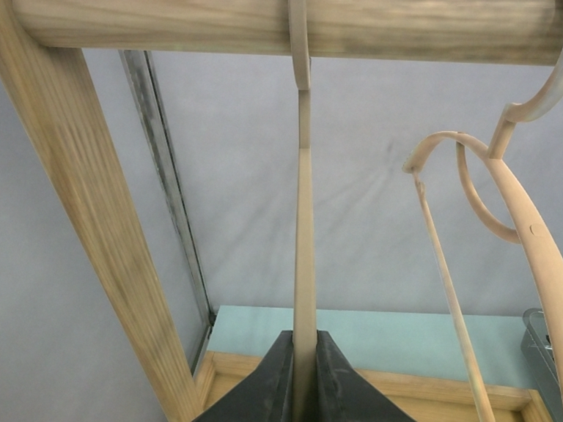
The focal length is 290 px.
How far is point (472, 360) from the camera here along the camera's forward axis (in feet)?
0.545

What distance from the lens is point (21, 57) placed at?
0.165 metres

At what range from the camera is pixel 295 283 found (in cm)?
10.7

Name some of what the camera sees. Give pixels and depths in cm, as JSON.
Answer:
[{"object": "thin wooden hanger", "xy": [301, 338], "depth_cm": 9.3}]

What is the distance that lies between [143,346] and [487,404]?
28.7cm

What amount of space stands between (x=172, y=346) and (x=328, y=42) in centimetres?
35.0

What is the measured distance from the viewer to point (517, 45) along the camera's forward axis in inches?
4.93

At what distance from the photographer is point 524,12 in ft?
0.393

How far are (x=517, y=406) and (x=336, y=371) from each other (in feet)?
2.049

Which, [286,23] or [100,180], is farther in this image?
[100,180]

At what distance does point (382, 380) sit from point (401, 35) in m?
0.522

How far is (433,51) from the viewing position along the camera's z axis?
0.135 meters

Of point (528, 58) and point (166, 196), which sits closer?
point (528, 58)

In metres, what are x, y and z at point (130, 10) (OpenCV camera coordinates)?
(-0.072, -0.097, 0.149)

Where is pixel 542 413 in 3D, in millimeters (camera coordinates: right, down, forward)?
(411, 318, 425)

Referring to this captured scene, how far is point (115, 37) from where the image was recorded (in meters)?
0.159

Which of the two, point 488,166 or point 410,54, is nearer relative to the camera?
point 410,54

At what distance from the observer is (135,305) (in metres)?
0.276
